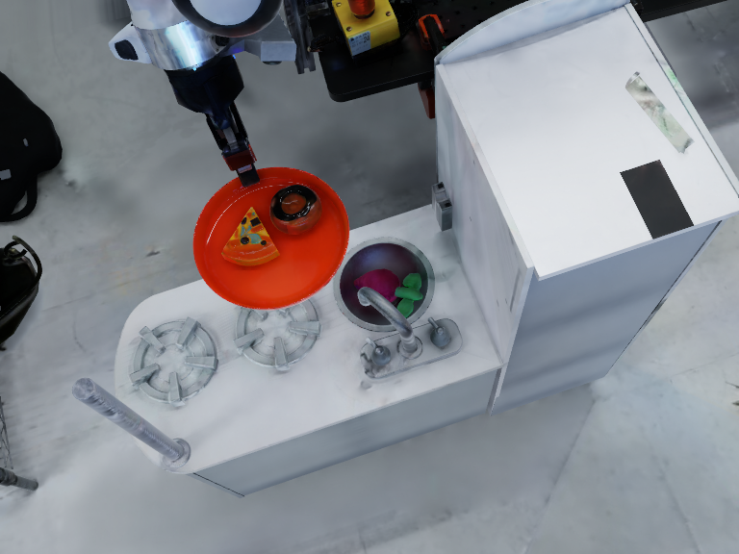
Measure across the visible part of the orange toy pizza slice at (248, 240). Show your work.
Real size ≈ 5.7 cm
Endpoints: (223, 255), (266, 230)
Apparent size = √((266 − 223)² + (255 − 230)²) = 50 px
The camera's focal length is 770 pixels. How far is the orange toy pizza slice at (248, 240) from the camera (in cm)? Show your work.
Depth = focal length × real size / apparent size = 770 × 5.7 / 50 = 87.8 cm
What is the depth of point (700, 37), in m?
1.895
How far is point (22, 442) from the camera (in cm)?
164.4
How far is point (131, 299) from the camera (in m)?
1.753
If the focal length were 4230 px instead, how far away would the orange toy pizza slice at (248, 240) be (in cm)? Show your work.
Depth = focal length × real size / apparent size = 4230 × 5.7 / 50 = 482.2 cm
